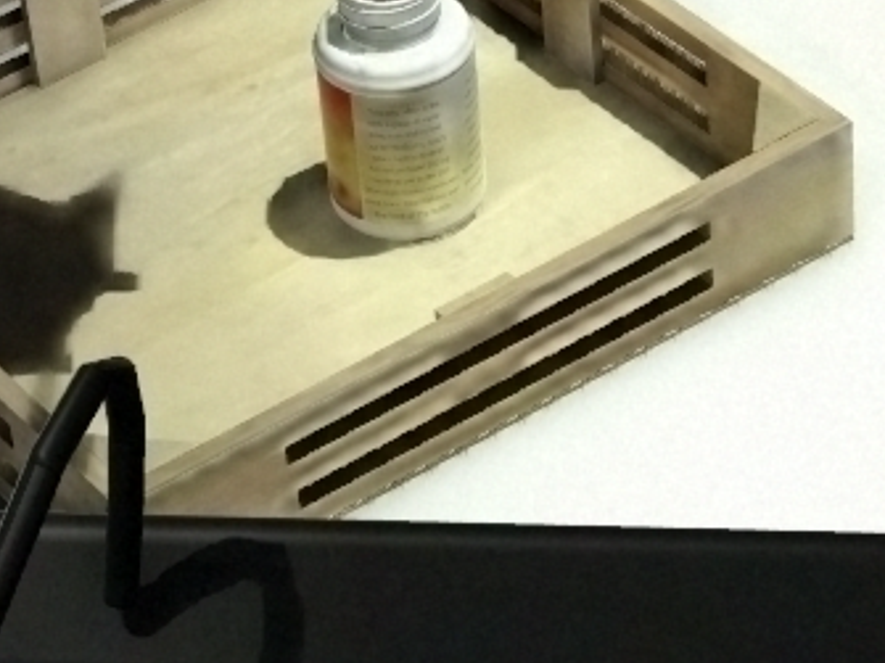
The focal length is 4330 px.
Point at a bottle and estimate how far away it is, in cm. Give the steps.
Location: (381, 117)
Edges: (320, 99), (478, 87)
Size in the image = √((478 - 320)² + (99 - 87)²) = 158 px
Physical size ≈ 5.4 cm
Depth = focal length × physical size / size in the image = 4330 × 5.4 / 158 = 148.0 cm
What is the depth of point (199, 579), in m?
0.70
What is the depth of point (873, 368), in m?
1.44
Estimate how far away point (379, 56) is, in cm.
146.9
